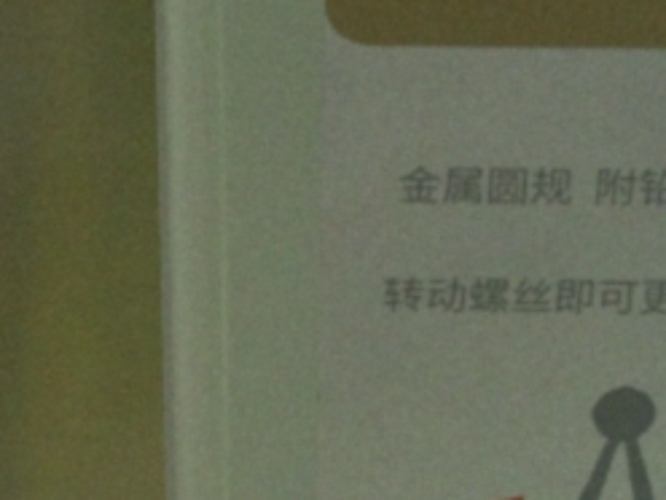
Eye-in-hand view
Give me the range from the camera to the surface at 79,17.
0.093 m
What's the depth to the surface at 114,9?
0.093 m
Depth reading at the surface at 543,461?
0.083 m
